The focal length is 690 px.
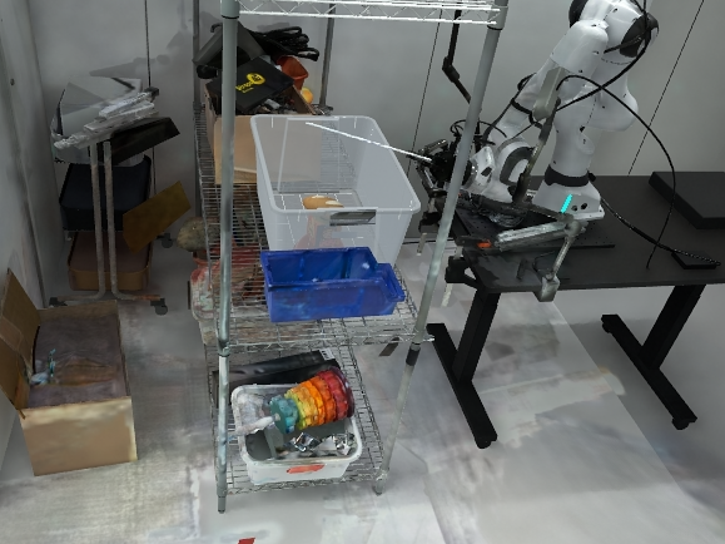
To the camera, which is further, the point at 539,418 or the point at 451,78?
the point at 539,418

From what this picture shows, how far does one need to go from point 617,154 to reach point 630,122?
148.6cm

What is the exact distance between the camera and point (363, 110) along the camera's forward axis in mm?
2944

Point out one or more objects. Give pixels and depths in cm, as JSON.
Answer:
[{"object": "blue plastic bin", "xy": [292, 293], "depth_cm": 169.3}, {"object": "flat black box", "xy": [251, 82], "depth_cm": 226.0}]

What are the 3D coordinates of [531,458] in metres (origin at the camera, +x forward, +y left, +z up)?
(2.444, -0.587, -0.647)

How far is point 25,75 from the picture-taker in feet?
7.72

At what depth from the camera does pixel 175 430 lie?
2.31m

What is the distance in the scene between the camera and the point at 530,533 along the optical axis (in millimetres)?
2205

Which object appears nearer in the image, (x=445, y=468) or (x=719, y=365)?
(x=445, y=468)

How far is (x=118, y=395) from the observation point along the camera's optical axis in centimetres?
206.0

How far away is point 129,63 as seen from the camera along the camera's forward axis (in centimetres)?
261.1

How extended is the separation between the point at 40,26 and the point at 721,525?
291.3 cm

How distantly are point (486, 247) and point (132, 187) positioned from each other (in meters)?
1.35

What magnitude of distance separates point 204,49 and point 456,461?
168.6 cm

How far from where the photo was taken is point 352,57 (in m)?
2.79

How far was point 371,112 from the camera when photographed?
2955 millimetres

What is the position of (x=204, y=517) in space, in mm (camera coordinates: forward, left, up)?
(2076, 478, -741)

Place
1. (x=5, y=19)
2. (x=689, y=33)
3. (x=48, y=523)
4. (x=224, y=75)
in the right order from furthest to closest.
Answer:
(x=689, y=33), (x=5, y=19), (x=48, y=523), (x=224, y=75)
